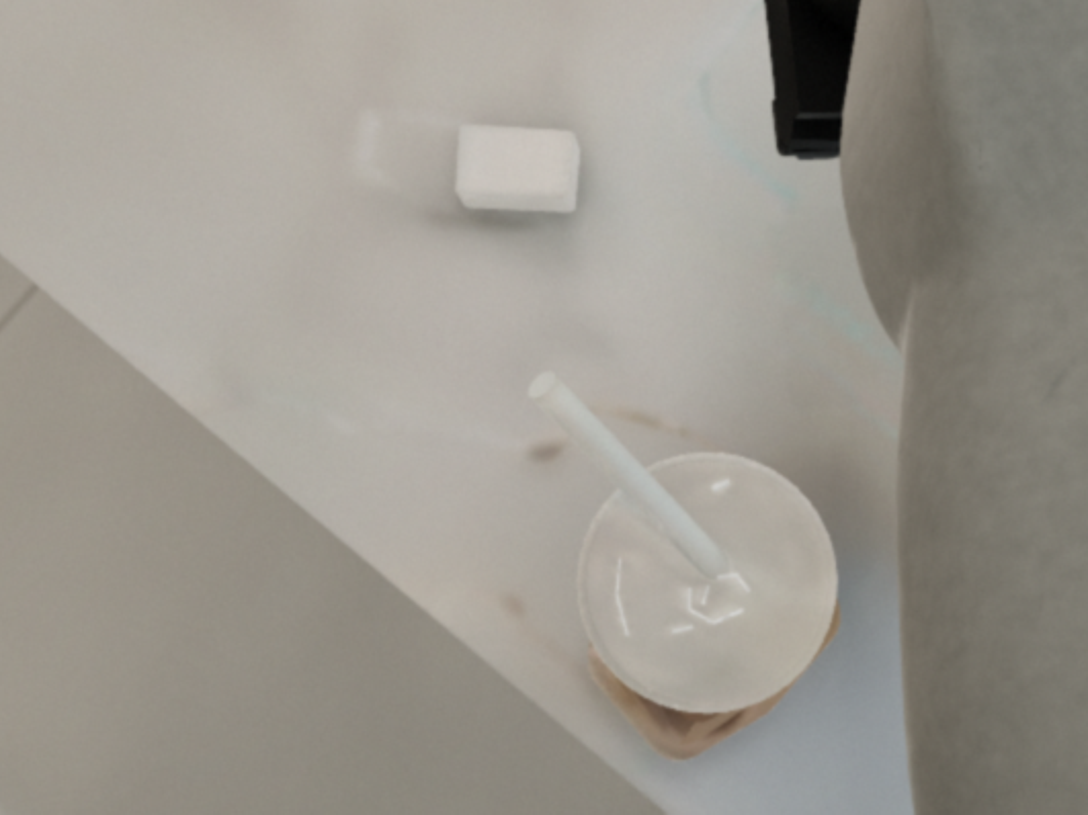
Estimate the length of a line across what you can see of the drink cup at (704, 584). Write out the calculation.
Actual size: about 8.8 cm
Endpoints: (610, 654), (804, 512)
Size in pixels = sqrt((804 - 610)^2 + (654 - 512)^2) = 240 px
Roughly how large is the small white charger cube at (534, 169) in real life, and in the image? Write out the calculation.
Actual size: about 5.5 cm
Endpoints: (457, 165), (577, 172)
Size in pixels = sqrt((577 - 457)^2 + (172 - 165)^2) = 120 px
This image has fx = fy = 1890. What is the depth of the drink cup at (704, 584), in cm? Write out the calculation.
Depth = focal length * actual size / size in pixels = 1890 * 8.8 / 240 = 69.3 cm
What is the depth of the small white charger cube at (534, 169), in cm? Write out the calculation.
Depth = focal length * actual size / size in pixels = 1890 * 5.5 / 120 = 86.6 cm
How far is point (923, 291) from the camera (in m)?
0.440
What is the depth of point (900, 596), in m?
0.418
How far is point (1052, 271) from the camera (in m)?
0.409
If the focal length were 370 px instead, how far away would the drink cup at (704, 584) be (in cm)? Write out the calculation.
Depth = focal length * actual size / size in pixels = 370 * 8.8 / 240 = 13.6 cm
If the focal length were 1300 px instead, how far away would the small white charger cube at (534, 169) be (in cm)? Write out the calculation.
Depth = focal length * actual size / size in pixels = 1300 * 5.5 / 120 = 59.6 cm
